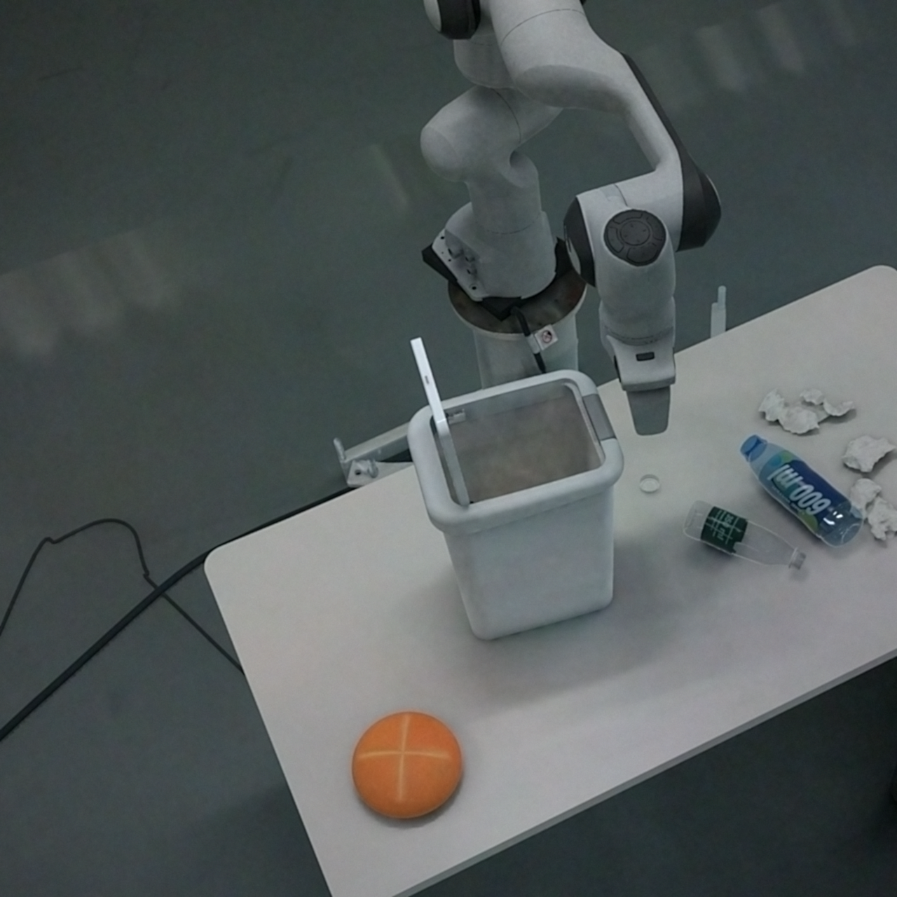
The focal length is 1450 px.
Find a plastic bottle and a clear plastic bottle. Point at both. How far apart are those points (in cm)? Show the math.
Plastic bottle: at (833, 510), depth ≈ 205.5 cm
Clear plastic bottle: at (744, 544), depth ≈ 206.5 cm
Difference across the image ≈ 13.3 cm
Depth difference = 206.5 - 205.5 = 1.0 cm
Distance = √(difference across the image² + depth difference²) = √(13.3² + 1.0²) = 13.3 cm
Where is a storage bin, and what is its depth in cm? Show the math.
Position in the image: (510, 448)
Opposite edges: (423, 497), (619, 444)
Span in the image = √((619 - 423)² + (497 - 444)²) = 203 px
Real span ≈ 25.5 cm
Depth = focal length · real span / span in the image = 1450 · 25.5 / 203 = 182.1 cm
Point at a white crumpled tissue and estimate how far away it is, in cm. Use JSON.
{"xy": [855, 453], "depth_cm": 216.5}
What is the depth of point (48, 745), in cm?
290.4
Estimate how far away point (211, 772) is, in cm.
282.7
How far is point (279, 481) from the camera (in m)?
3.219
